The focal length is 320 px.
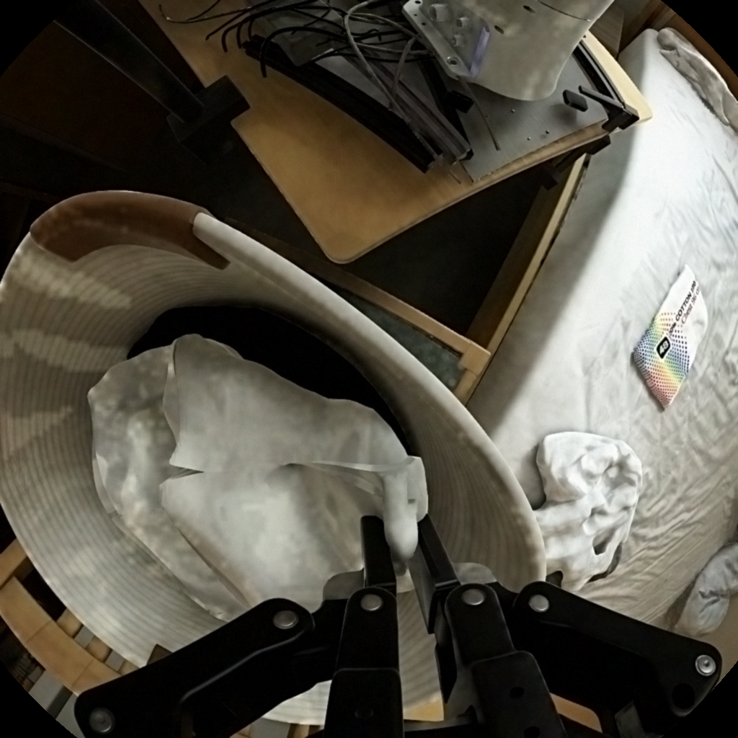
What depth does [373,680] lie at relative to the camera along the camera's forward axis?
0.036 meters

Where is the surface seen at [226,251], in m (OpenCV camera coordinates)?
(-0.047, -0.039, 0.095)

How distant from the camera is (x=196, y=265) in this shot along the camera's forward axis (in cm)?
17.4

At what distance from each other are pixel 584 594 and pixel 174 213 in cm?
96.9

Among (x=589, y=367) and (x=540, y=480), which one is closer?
(x=589, y=367)

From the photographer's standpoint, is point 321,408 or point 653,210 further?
point 653,210

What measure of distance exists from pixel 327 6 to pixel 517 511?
502mm

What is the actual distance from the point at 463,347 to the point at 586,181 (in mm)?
534

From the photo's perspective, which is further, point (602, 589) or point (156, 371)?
point (602, 589)

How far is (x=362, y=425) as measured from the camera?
0.116 m

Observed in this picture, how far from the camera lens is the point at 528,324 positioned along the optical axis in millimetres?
543

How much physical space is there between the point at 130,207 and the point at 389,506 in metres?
0.140

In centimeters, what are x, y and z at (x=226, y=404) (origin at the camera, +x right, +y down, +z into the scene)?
(-5.8, 1.5, 12.4)

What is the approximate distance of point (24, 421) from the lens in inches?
6.62

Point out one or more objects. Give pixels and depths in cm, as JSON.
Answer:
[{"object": "white cloth", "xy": [596, 510], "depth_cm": 42.3}]

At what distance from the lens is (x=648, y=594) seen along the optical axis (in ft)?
1.827

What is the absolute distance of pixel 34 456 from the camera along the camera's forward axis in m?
0.182

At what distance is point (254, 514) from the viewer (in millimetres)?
118
